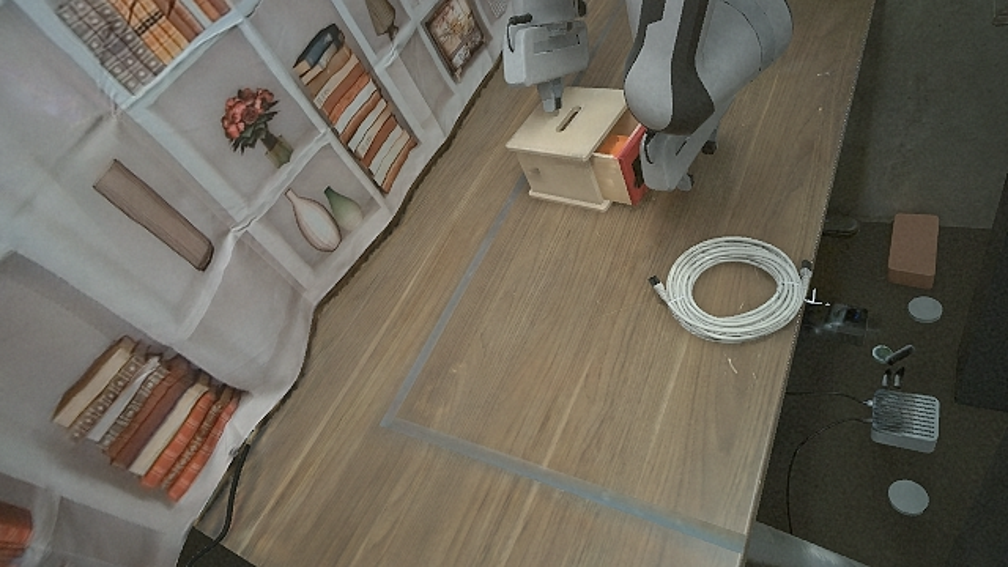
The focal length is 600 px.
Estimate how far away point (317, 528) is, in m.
0.746
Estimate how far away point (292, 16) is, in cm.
87.8
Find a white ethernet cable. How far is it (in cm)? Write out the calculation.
Position in the image: (707, 323)
Opposite edges: (679, 324), (787, 255)
Apparent size = √((787 − 679)² + (324 − 255)²) = 128 px
Actual size ≈ 15.0 cm
Distance = focal length × actual size ÷ apparent size = 600 × 15.0 ÷ 128 = 70.3 cm
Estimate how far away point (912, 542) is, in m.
1.232
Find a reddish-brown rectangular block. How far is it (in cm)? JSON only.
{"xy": [919, 259], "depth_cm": 155.4}
